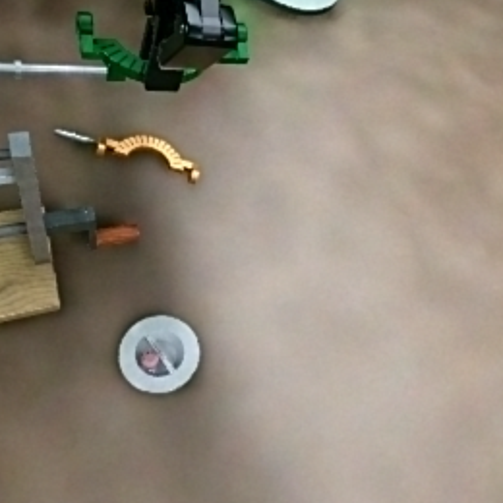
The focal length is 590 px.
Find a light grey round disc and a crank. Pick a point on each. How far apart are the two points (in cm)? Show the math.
Light grey round disc: pixel (159, 333), depth ≈ 57.0 cm
Crank: pixel (14, 229), depth ≈ 51.8 cm
Offset in the image plane ≈ 15.5 cm
Depth offset = 57.0 - 51.8 = 5.2 cm
Distance = sqrt(offset in the image plane^2 + depth offset^2) = sqrt(15.5^2 + 5.2^2) = 16.3 cm
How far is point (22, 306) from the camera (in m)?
0.540
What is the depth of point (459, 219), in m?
0.767
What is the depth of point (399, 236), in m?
0.724
